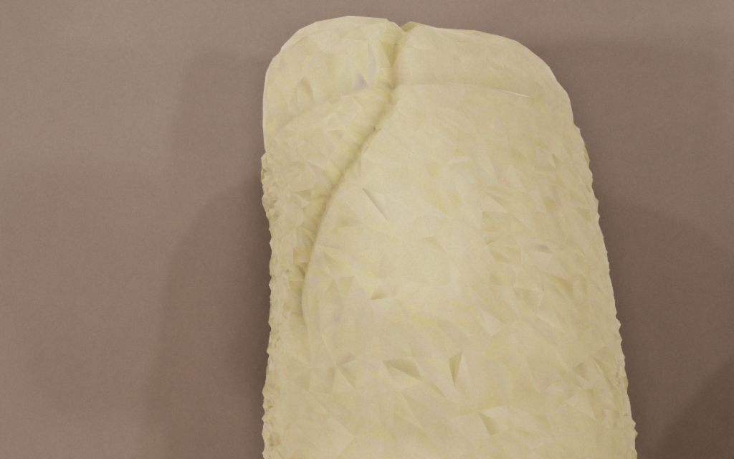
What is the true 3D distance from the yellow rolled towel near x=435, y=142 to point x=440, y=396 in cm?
Going straight from the yellow rolled towel near x=435, y=142 to point x=440, y=396 covers 4.9 cm.
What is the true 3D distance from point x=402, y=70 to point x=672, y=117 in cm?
Going straight from point x=402, y=70 to point x=672, y=117 covers 11.5 cm.
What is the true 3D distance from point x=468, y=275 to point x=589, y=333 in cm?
Going straight from point x=468, y=275 to point x=589, y=333 covers 2.9 cm.
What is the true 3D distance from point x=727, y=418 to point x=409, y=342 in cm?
Going straight from point x=727, y=418 to point x=409, y=342 covers 11.7 cm.
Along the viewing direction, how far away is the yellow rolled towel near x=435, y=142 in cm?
The depth of the yellow rolled towel near x=435, y=142 is 17.0 cm.
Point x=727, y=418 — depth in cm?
The z-distance from the camera to point x=727, y=418 is 23.2 cm.
